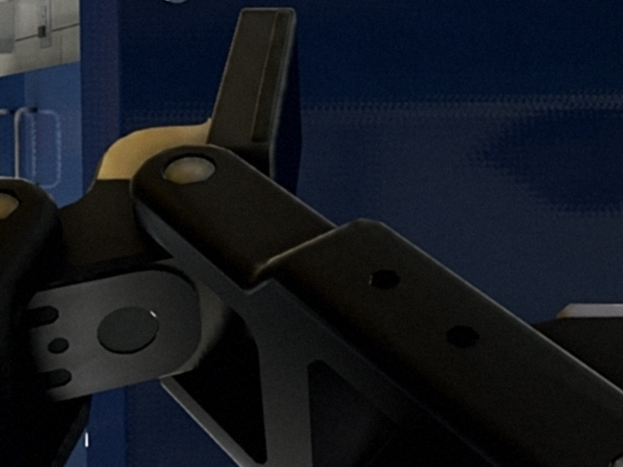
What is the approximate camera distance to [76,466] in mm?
1539

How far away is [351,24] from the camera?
0.30m

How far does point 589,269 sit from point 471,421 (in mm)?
281

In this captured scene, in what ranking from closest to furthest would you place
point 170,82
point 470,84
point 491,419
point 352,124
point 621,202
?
point 491,419, point 170,82, point 352,124, point 470,84, point 621,202

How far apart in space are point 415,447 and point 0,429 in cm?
3.3

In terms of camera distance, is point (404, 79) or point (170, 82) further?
point (404, 79)

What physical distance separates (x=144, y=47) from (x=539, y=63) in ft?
0.41

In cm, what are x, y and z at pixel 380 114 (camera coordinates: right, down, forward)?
(1.8, -3.1, 30.6)

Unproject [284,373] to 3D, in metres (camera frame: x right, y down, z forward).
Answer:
(-0.002, 0.012, 0.102)

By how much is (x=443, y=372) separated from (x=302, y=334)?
1.5cm

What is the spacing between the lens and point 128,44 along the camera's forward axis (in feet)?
0.87

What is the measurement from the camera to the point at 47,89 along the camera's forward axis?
158.3cm

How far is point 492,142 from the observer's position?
12.93 inches

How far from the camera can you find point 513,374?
3.35 inches

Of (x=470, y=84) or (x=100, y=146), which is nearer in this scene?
(x=100, y=146)

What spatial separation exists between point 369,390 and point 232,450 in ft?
0.11

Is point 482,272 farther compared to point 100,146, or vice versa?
point 482,272

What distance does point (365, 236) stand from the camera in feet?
0.33

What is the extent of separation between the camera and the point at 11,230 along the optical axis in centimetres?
10.9

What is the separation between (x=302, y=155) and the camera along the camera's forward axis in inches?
11.53

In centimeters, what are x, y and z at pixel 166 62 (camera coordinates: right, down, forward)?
(-3.3, -3.9, 27.0)

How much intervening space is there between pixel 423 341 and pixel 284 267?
1.4cm

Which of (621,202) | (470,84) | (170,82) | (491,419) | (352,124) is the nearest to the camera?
(491,419)
